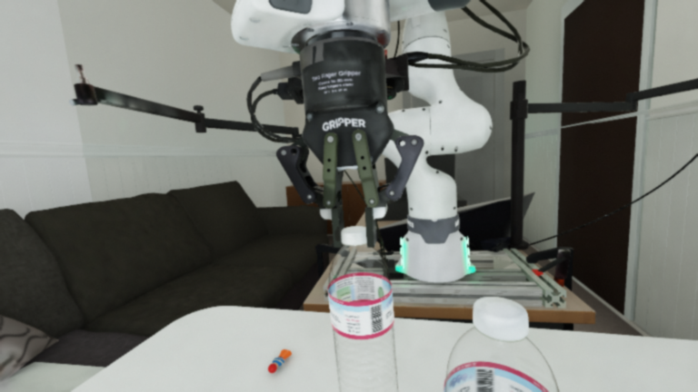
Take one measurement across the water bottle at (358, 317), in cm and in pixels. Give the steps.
Real size ≈ 6.2 cm
Edge pixels: (330, 320), (394, 315)
Size in pixels = √((394 - 330)² + (320 - 315)²) = 64 px
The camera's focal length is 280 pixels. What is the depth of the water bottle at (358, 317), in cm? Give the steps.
Distance from the camera = focal length × real size / size in pixels = 280 × 6.2 / 64 = 27.1 cm
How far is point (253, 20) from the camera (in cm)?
19.8
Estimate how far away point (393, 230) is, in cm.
86.9
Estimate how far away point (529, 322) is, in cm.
58.3
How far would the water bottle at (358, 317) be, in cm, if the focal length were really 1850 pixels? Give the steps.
Distance from the camera = focal length × real size / size in pixels = 1850 × 6.2 / 64 = 179.2 cm
